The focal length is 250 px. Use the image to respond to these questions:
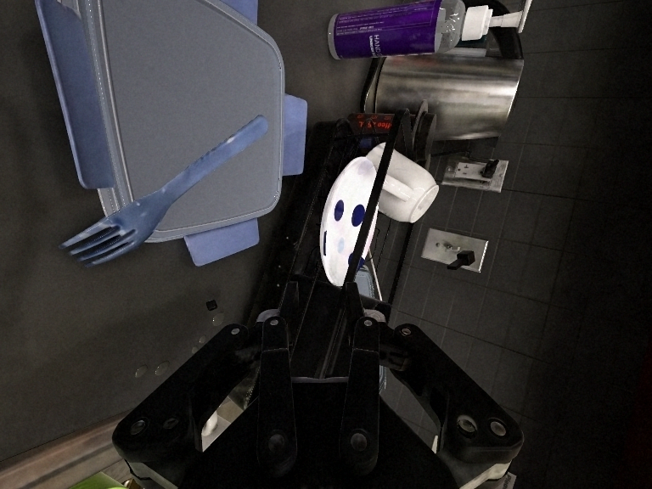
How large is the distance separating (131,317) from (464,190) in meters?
0.574

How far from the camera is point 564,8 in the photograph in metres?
0.512

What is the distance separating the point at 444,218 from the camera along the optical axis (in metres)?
0.534

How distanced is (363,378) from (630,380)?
0.569 meters

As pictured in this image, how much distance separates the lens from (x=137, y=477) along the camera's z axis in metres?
0.087

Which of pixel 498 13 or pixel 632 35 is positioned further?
pixel 632 35

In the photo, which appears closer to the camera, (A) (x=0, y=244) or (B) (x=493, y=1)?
(A) (x=0, y=244)

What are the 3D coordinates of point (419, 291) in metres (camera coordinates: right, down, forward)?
(0.195, 0.098, 0.529)

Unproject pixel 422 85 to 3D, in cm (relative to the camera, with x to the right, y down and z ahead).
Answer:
(16.2, -26.8, 42.8)

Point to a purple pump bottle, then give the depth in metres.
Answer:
(396,33), 0.287 metres

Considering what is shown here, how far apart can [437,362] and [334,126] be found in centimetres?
27.9

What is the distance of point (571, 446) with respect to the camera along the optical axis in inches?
16.02

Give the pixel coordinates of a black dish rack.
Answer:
(338, 311)

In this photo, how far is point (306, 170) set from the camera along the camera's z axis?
0.312 meters

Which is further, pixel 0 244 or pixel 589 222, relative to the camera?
pixel 589 222

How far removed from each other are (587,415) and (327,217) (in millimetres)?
545

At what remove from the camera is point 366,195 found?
0.311 metres

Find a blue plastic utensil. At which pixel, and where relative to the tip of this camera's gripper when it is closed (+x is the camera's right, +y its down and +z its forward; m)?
(131, 221), offset (-0.118, -0.047, -0.019)

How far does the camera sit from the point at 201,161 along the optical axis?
193mm

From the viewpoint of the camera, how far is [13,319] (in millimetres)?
137
